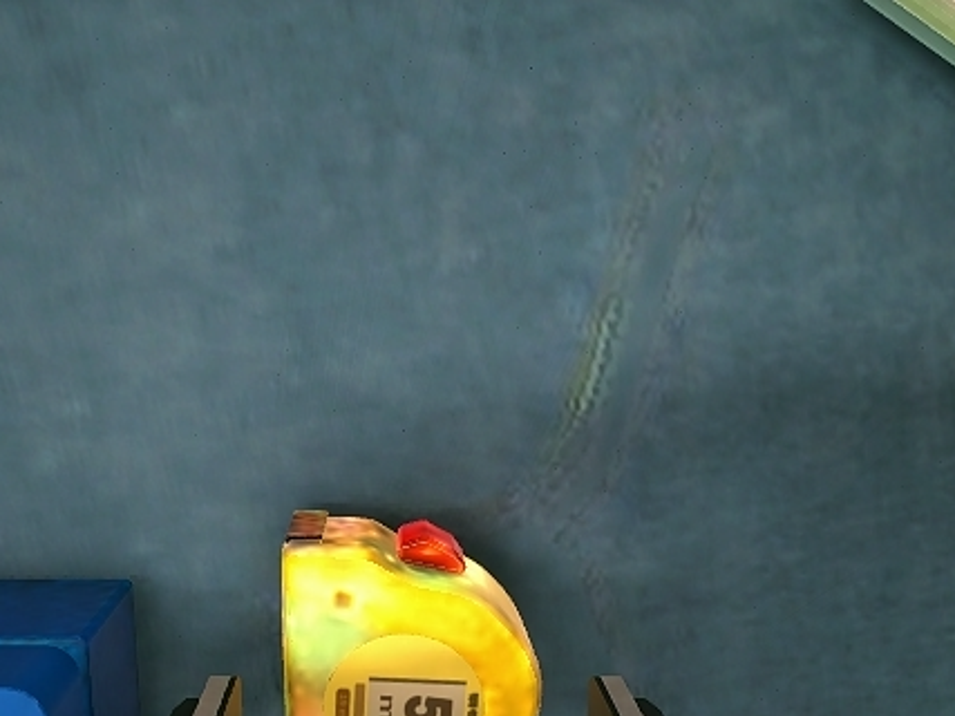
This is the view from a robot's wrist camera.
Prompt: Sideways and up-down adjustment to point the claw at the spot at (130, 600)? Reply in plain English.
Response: Jog 0.079 meters to the left and 0.015 meters up.

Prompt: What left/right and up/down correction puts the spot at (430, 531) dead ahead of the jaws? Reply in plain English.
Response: Go 0.004 meters to the right and 0.040 meters up.

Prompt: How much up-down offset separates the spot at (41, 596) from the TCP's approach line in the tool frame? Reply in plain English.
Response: Offset is 0.020 meters up.

